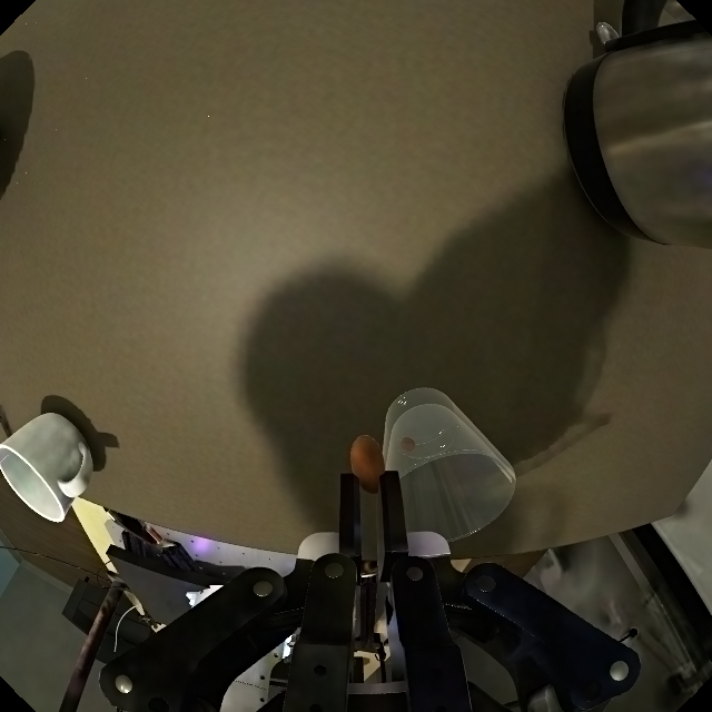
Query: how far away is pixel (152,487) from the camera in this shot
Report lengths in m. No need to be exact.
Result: ~0.26 m
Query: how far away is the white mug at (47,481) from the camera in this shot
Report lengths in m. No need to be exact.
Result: ~0.17 m
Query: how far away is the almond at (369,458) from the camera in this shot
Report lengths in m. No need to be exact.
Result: ~0.11 m
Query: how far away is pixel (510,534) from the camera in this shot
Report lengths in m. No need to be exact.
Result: ~0.30 m
